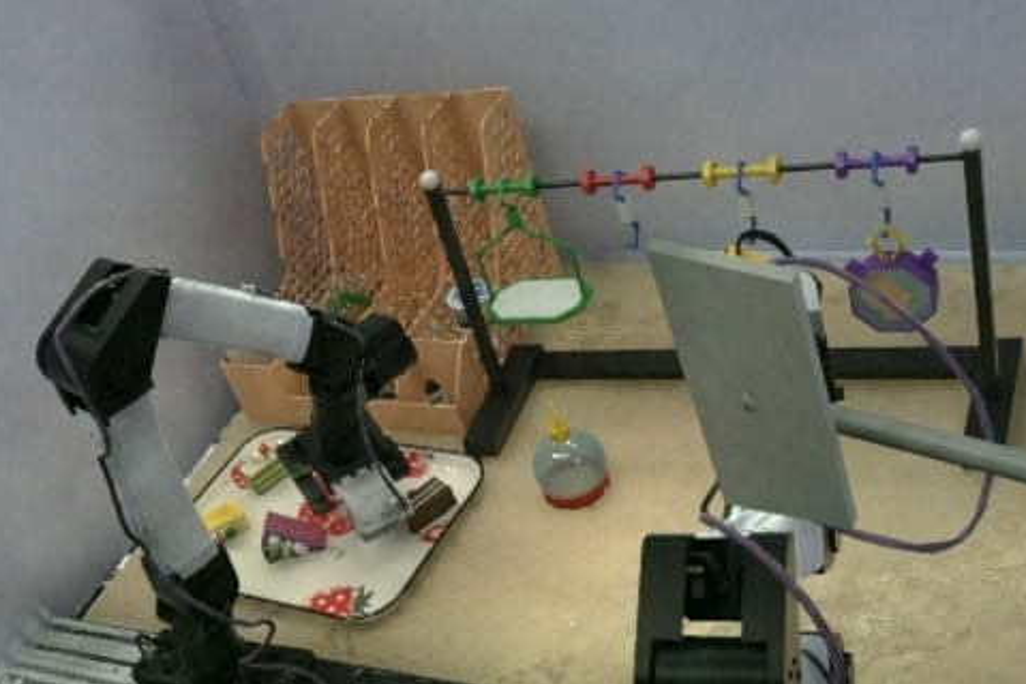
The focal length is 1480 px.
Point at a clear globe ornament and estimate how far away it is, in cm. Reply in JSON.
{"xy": [577, 466], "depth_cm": 153.8}
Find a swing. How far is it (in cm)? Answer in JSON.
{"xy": [566, 299], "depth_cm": 158.7}
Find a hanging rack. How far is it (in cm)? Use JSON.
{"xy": [498, 421], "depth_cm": 168.7}
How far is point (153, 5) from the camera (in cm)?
178.5
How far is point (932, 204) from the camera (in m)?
1.693
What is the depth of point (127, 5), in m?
1.748
